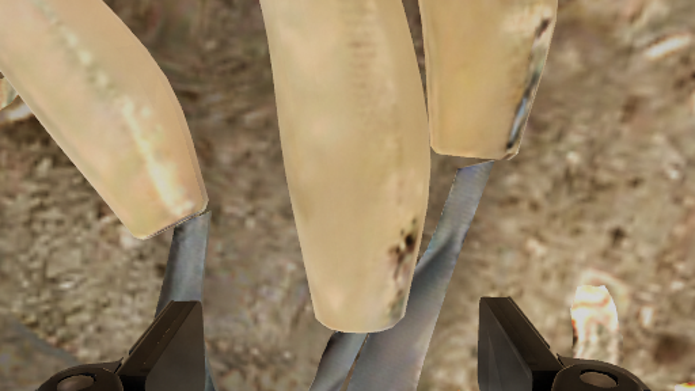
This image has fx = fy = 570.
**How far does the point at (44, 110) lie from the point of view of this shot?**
17.9 centimeters.

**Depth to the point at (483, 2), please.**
16.9 centimeters.

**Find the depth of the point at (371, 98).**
16.4 centimeters.

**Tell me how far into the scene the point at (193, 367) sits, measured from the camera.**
11.9 centimeters.

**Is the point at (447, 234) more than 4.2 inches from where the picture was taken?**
Yes.

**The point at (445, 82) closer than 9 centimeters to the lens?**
No.

